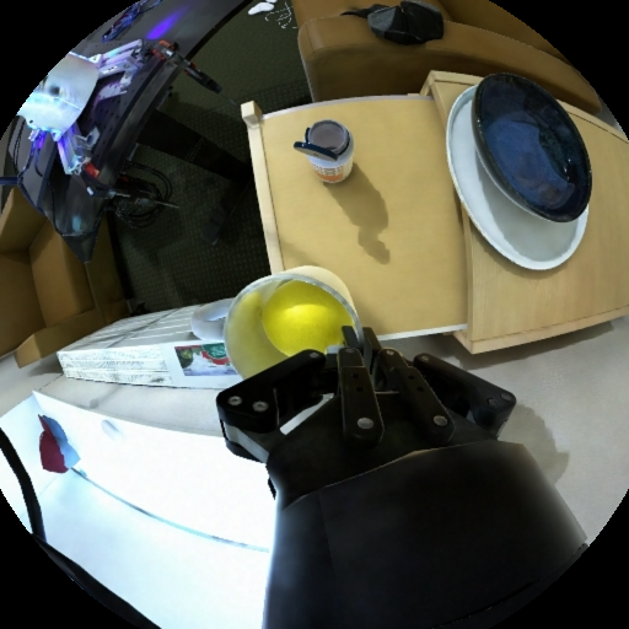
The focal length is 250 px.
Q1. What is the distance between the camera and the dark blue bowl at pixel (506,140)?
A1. 188 mm

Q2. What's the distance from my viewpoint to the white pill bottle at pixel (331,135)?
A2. 230 mm

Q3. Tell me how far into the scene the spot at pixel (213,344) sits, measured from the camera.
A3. 477 mm

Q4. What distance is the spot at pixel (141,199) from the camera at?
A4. 340 mm

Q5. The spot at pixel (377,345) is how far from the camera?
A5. 137 mm

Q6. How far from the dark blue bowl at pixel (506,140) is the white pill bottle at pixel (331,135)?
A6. 226 mm

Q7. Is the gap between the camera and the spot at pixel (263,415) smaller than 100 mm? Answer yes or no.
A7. Yes

